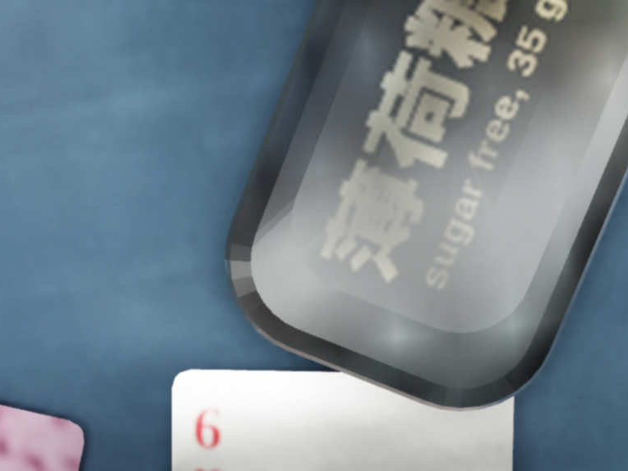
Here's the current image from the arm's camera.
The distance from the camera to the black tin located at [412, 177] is 5.1 inches.
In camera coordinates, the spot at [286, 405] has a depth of 6.3 inches.
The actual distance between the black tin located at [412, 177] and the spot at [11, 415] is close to 3.2 inches.
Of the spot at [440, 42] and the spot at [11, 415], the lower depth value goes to the spot at [440, 42].
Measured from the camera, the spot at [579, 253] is 5.1 inches away.
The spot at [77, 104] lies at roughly 6.2 inches from the camera.
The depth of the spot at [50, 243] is 6.3 inches.
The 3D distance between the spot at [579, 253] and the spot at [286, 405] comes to 2.2 inches.
